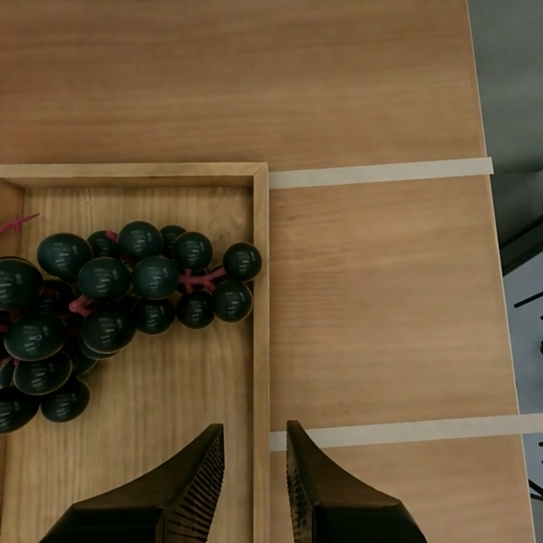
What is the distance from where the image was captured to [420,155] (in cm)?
17.5

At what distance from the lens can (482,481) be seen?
0.160 metres

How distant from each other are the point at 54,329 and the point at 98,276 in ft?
0.098

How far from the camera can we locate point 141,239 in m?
0.121

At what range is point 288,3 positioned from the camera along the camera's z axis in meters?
0.183

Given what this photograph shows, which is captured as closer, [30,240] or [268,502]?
[268,502]

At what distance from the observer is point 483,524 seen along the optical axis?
15.8cm

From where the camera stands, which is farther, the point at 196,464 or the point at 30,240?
the point at 30,240

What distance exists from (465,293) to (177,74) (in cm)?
23.8

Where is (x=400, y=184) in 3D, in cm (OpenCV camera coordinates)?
(8.4, -5.7, 17.4)

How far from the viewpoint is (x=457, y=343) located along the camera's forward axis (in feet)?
0.544

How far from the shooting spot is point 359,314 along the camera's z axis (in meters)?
0.167

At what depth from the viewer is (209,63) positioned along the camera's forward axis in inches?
7.09

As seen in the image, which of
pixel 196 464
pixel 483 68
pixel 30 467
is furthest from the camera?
pixel 483 68

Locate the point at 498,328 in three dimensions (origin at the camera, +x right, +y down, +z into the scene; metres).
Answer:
(0.143, 0.036, 0.167)

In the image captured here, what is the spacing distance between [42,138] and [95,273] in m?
0.139

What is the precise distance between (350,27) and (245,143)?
10.9cm
